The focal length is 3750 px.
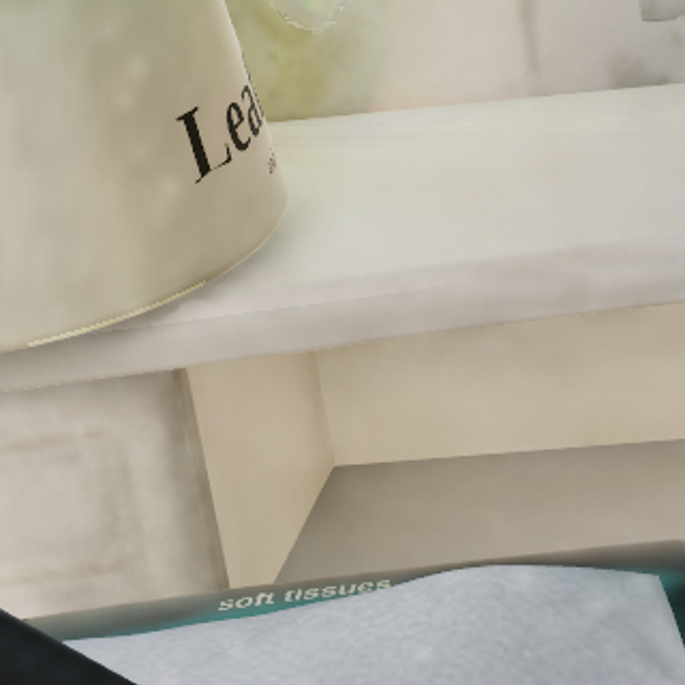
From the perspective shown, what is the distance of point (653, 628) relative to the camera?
67.3 centimetres

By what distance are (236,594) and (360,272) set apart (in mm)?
108

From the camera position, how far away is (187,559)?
0.836m

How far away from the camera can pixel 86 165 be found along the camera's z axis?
78.6cm

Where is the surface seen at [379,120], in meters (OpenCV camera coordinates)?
(0.009, -0.053, 0.901)

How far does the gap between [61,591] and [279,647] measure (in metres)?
0.172

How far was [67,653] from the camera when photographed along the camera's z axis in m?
0.393

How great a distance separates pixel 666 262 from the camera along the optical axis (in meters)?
0.785

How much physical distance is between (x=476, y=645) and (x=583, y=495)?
0.250 m

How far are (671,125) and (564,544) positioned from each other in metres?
0.104

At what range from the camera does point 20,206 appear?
0.782m

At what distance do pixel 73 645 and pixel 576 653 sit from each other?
94 millimetres

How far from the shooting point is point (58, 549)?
834 mm

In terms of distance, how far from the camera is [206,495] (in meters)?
0.836

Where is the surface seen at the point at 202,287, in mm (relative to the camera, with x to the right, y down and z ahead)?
(-30, -12, 809)

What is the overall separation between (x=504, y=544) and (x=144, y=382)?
116 mm

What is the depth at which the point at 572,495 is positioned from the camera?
914mm

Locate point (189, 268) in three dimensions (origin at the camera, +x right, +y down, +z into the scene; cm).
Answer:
(-3.3, -1.6, 80.2)
